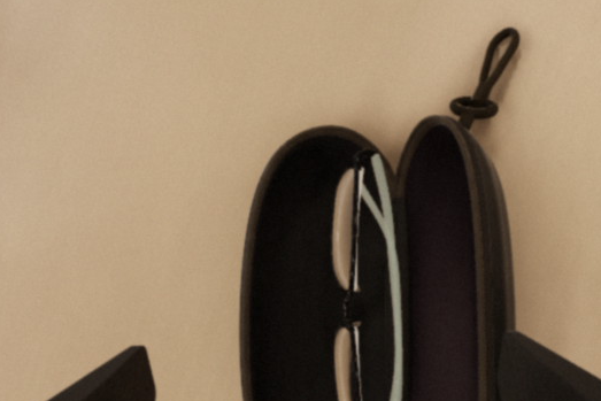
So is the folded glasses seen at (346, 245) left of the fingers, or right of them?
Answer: Right.
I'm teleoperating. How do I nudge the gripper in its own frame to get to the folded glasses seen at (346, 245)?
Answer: 0.4 inches to the right, 1.5 inches down and 4.5 inches forward.
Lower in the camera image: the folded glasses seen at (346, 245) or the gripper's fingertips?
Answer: The gripper's fingertips.
